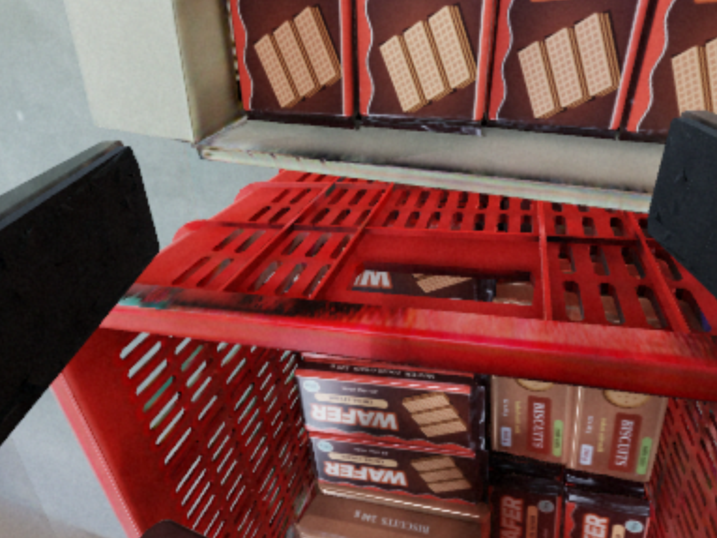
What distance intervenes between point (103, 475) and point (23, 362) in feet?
1.01

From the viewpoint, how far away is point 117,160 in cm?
8.4

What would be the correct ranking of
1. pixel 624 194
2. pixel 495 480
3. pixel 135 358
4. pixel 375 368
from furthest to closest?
pixel 495 480, pixel 375 368, pixel 135 358, pixel 624 194

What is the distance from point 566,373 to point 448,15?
22.1cm

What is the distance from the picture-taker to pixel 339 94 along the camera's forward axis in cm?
32.5

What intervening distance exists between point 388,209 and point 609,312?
10.41 inches

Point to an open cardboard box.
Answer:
(118,17)

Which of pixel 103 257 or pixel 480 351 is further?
pixel 480 351

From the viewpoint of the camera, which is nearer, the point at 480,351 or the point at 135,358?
the point at 480,351

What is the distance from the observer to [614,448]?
0.52m

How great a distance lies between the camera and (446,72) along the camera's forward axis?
0.31 meters

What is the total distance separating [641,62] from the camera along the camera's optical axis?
0.29 m

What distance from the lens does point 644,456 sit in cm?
51.3

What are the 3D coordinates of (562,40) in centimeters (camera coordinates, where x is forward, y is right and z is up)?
(29.5, 12.7, 14.2)

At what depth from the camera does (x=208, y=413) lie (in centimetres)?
40.6

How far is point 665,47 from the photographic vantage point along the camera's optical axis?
279 mm

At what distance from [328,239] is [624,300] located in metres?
0.17

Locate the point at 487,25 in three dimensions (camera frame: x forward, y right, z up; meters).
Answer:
(0.286, 0.078, 0.147)
